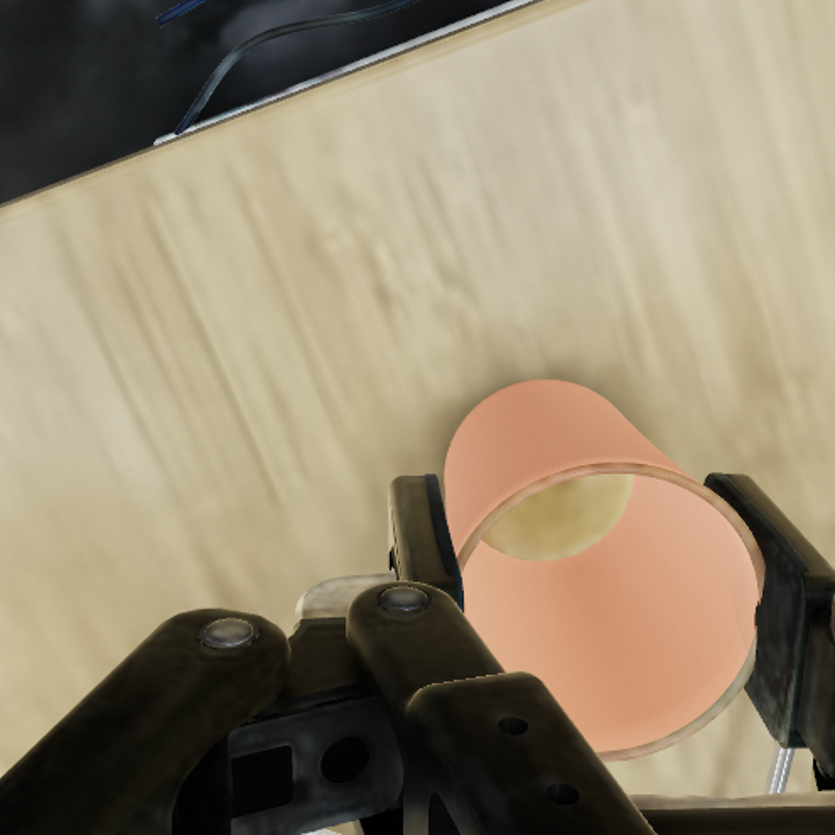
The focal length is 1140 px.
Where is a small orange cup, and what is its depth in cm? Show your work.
Pixel: (682, 618)
Edges: (453, 436), (735, 698)
Apparent span = √((735 − 453)² + (698 − 436)²) = 385 px
Physical span ≈ 5.6 cm
Depth = focal length × physical span ÷ apparent span = 1140 × 5.6 ÷ 385 = 16.6 cm
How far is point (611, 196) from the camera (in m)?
0.19
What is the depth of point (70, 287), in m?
0.19
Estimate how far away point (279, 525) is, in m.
0.20
